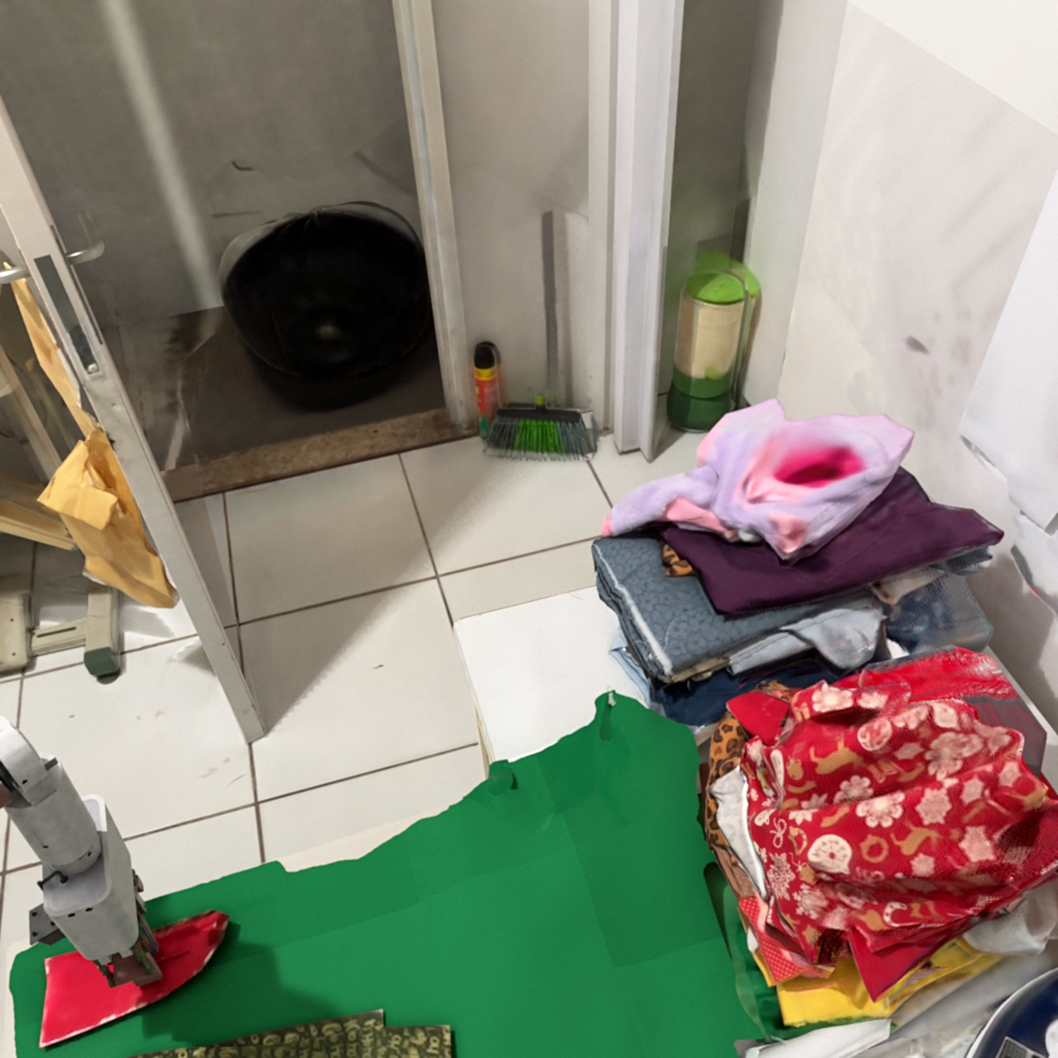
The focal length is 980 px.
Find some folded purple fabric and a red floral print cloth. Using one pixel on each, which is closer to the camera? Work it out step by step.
Folded purple fabric: pixel (867, 542), depth ≈ 93.8 cm
Red floral print cloth: pixel (977, 812), depth ≈ 74.1 cm
Depths: 74.1 < 93.8
Answer: red floral print cloth
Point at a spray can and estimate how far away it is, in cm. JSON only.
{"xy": [481, 378], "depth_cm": 242.5}
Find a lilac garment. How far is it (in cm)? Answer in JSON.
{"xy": [774, 469], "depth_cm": 88.0}
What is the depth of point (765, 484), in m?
0.864
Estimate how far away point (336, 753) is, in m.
1.945
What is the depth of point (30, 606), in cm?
224.5
